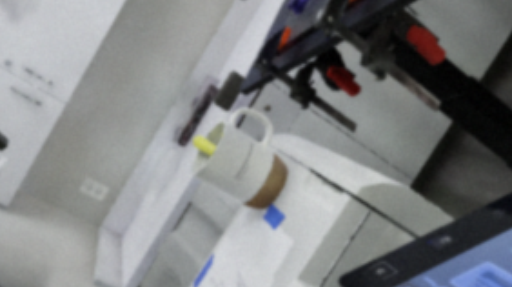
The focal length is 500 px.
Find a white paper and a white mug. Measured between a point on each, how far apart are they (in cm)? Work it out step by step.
White paper: pixel (256, 244), depth ≈ 67.8 cm
White mug: pixel (240, 171), depth ≈ 66.7 cm
Offset in the image plane ≈ 10.1 cm
Depth offset = 67.8 - 66.7 = 1.1 cm
Distance = sqrt(offset in the image plane^2 + depth offset^2) = sqrt(10.1^2 + 1.1^2) = 10.2 cm
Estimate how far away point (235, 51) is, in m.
2.17
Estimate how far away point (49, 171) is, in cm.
217.7
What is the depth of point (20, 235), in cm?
177.0
